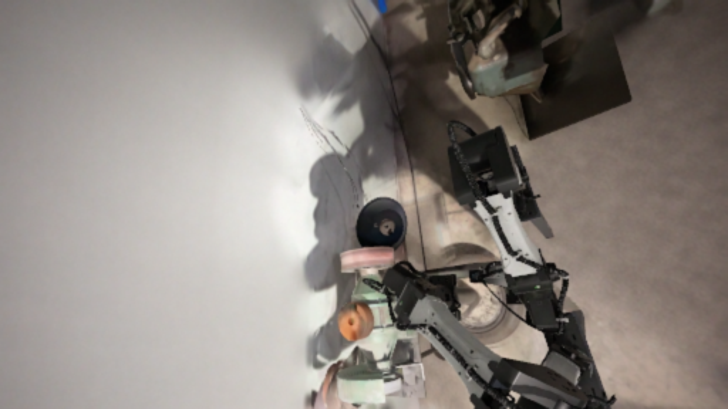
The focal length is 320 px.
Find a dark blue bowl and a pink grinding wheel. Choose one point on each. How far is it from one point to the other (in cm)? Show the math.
Dark blue bowl: pixel (386, 206), depth ≈ 105.9 cm
Pink grinding wheel: pixel (377, 260), depth ≈ 84.3 cm
Difference across the image ≈ 14.7 cm
Depth difference = 105.9 − 84.3 = 21.6 cm
Total distance = √(difference across the image² + depth difference²) = √(14.7² + 21.6²) = 26.1 cm
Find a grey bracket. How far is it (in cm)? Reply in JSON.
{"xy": [411, 367], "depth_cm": 87.2}
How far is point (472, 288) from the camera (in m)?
1.860
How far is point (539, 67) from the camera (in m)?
1.390
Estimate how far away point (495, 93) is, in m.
1.543
